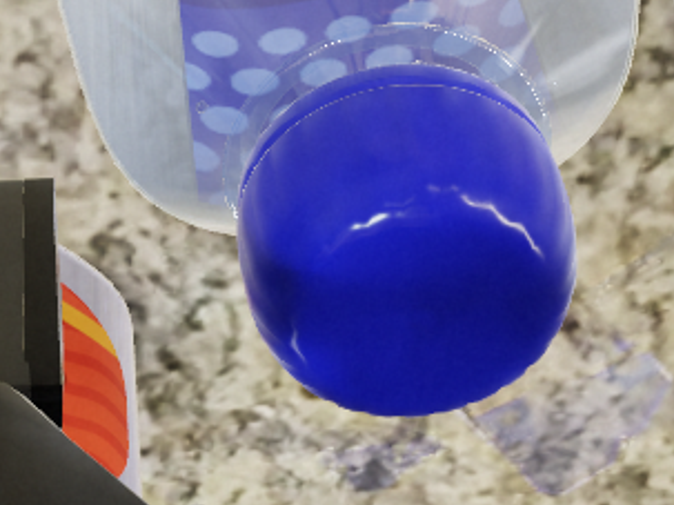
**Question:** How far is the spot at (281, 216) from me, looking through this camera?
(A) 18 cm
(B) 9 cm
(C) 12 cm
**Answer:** (A)

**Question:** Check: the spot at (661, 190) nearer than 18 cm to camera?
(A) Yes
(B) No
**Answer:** (B)

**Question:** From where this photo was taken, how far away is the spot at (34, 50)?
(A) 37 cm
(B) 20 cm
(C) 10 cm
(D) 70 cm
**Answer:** (A)

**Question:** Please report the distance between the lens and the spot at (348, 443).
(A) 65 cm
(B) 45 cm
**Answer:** (B)

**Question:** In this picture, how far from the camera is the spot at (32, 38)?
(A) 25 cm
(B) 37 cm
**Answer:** (B)

